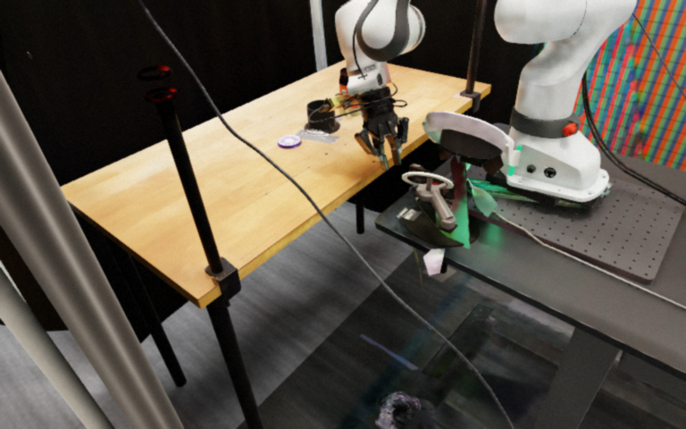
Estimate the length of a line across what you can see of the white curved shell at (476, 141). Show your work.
Physical span ≈ 20.4 cm
Edge pixels: (427, 113), (517, 165)
Span in the image = √((517 - 427)² + (165 - 113)²) = 104 px
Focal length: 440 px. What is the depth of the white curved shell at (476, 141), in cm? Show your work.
Depth = focal length × physical span / span in the image = 440 × 20.4 / 104 = 86.3 cm
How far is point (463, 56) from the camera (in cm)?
163.7
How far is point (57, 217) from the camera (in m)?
0.498
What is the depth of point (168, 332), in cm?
179.8
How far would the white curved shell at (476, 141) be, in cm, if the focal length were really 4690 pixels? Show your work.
Depth = focal length × physical span / span in the image = 4690 × 20.4 / 104 = 920.0 cm
